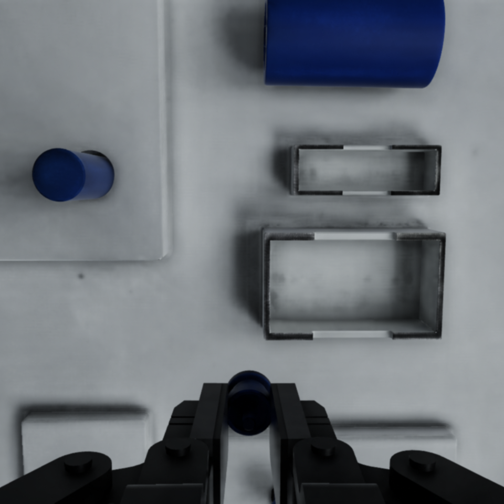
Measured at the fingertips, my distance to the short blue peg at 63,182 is nine centimetres.
